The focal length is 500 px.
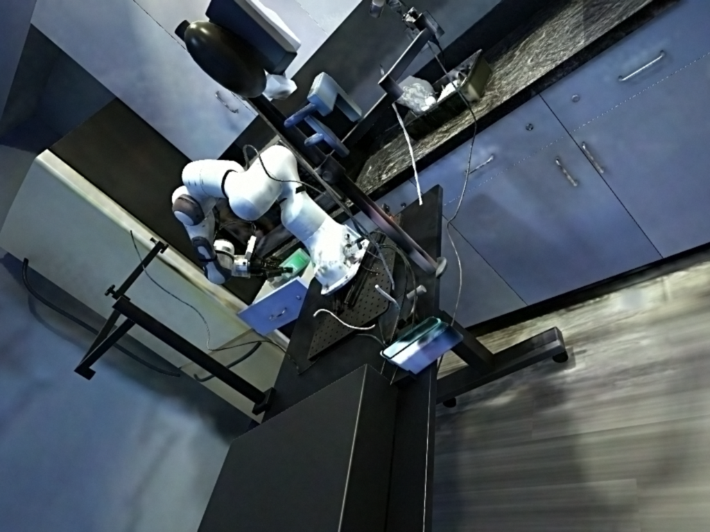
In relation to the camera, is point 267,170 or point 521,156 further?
point 521,156

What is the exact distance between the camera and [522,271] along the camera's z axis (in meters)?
1.845

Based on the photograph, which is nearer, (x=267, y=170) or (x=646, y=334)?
(x=267, y=170)

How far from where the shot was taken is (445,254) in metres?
1.903

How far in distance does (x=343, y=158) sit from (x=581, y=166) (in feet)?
3.002

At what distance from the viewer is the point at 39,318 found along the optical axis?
252.6cm

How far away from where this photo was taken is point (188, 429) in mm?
2811

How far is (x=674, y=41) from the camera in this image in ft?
3.960

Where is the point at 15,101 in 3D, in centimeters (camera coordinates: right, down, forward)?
(-172.1, -83.5, 253.3)

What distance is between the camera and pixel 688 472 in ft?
4.023

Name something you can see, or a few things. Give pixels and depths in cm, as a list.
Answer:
- cabinet door (521, 215): 168.0 cm
- green container (300, 256): 202.2 cm

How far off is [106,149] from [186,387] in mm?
1441

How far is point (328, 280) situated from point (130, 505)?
189.1 cm

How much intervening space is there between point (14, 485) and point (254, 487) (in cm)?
189.9

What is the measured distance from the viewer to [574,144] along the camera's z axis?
1.456m

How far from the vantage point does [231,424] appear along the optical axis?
2.990m

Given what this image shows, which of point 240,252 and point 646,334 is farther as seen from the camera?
point 240,252

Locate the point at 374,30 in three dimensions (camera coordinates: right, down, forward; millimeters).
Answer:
(76, -939, 1987)
